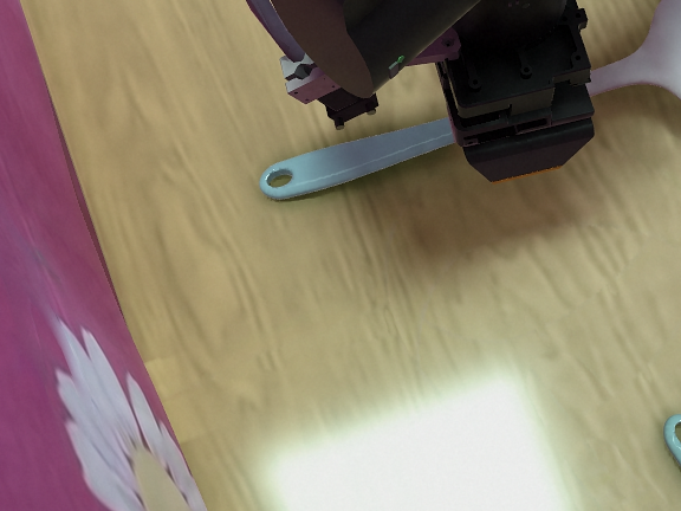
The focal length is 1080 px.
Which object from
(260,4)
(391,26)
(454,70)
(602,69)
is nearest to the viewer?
(391,26)

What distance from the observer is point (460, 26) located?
46.0 centimetres

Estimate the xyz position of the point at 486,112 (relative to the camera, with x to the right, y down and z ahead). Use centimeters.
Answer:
(6.3, -6.2, 46.4)

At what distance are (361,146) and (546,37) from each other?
0.547ft

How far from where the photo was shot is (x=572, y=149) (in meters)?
0.502

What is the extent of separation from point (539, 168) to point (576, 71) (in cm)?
7.0

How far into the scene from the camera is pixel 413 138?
0.603 m

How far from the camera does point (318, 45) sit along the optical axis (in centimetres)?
39.0

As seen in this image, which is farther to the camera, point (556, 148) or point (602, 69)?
point (602, 69)

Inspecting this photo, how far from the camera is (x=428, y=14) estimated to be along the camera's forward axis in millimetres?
370

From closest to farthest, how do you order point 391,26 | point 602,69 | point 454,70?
point 391,26 < point 454,70 < point 602,69

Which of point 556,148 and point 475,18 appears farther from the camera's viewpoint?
point 556,148

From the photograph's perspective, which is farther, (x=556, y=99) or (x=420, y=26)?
(x=556, y=99)

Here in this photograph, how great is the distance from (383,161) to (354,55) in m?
0.239

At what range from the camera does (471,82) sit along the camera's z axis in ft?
1.507

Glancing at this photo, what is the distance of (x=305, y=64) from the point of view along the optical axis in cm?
45.5

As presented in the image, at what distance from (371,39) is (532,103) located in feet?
0.418

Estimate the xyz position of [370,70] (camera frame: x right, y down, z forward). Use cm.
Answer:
(1.0, -6.3, 36.7)

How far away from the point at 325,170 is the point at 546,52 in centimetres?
17.9

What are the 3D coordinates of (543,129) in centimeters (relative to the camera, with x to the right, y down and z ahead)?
(9.3, -5.8, 49.0)

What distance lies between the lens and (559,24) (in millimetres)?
465

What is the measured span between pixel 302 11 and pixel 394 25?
3.5cm

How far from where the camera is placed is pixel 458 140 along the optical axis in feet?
1.578
